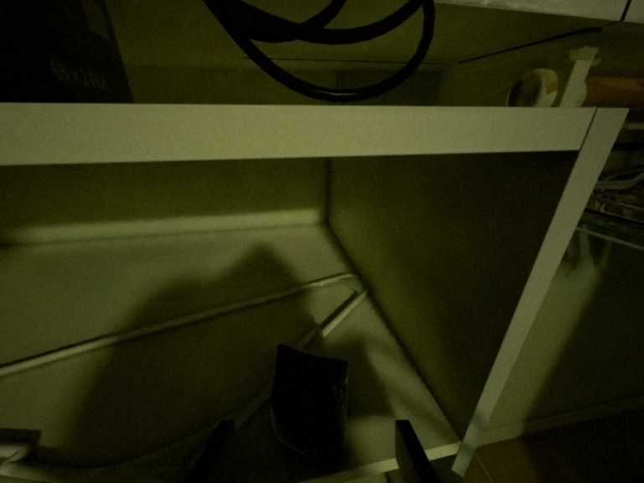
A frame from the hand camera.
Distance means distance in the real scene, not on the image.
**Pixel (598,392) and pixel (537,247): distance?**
1556 millimeters.

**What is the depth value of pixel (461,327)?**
150 millimeters.

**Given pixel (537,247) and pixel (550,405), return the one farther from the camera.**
Pixel (550,405).

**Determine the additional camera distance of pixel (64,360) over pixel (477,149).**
134 millimeters.

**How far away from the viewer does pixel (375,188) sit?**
259 millimeters.

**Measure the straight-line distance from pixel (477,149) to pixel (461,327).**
112 millimeters.

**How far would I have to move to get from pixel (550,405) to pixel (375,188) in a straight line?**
1358 millimeters.

